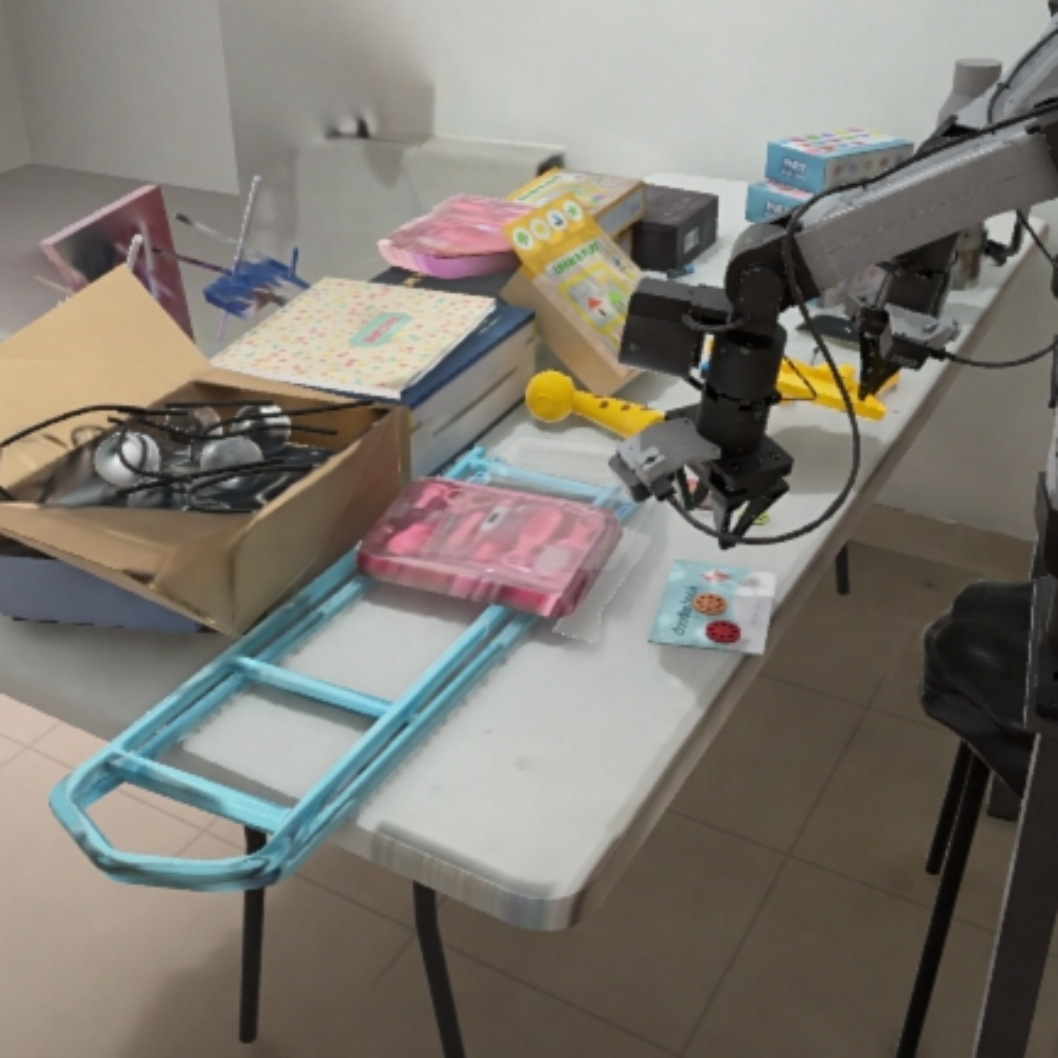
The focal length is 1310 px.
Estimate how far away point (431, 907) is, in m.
1.295
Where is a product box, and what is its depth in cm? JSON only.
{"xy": [599, 277], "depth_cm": 161.2}
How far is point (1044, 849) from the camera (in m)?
1.154
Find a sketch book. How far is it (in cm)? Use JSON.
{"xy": [406, 338], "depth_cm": 146.8}
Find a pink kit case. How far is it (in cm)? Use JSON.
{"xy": [582, 616], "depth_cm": 114.3}
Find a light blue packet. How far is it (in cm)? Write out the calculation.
Location: (700, 577)
Edges: (662, 600), (769, 614)
Apparent size = sqrt((769 - 662)**2 + (614 - 600)**2) = 108 px
Physical size ~ 9.4 cm
Distance = focal length * physical size / apparent size = 1310 * 9.4 / 108 = 114.0 cm
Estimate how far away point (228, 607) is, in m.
1.089
